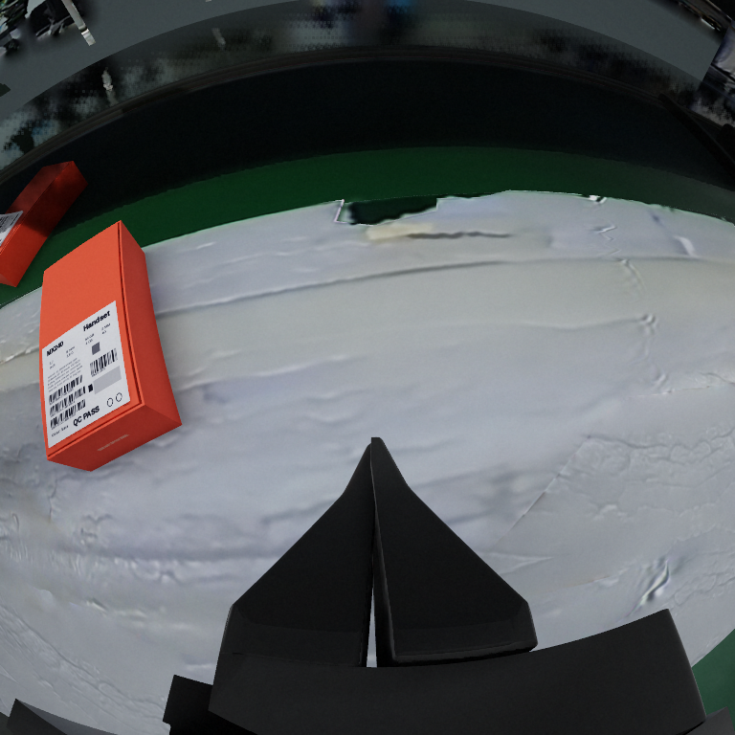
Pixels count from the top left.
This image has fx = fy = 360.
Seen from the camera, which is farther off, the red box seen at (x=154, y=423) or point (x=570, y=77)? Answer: point (x=570, y=77)
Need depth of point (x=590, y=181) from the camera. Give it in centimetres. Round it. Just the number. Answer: 34
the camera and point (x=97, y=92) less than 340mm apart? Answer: No.
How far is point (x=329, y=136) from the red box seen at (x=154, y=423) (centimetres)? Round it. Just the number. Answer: 36
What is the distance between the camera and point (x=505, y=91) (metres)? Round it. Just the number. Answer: 0.43
